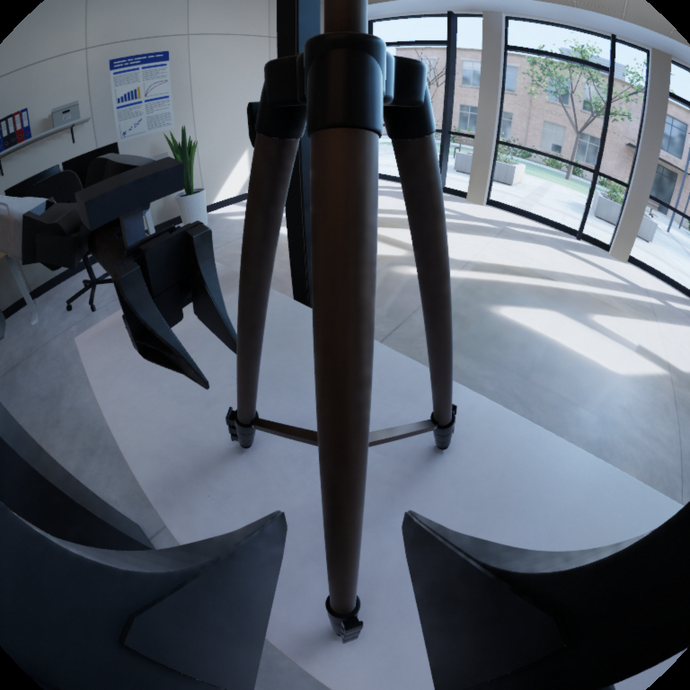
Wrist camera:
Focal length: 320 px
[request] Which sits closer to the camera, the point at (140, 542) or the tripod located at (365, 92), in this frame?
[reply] the tripod located at (365, 92)
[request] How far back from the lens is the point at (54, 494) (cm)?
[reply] 44.4 cm
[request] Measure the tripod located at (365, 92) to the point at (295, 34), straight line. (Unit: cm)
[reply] 61.2 cm
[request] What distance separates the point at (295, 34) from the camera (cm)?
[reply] 37.9 cm
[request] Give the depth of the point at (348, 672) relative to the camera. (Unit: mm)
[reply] 177 mm
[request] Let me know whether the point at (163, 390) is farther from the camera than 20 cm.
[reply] yes
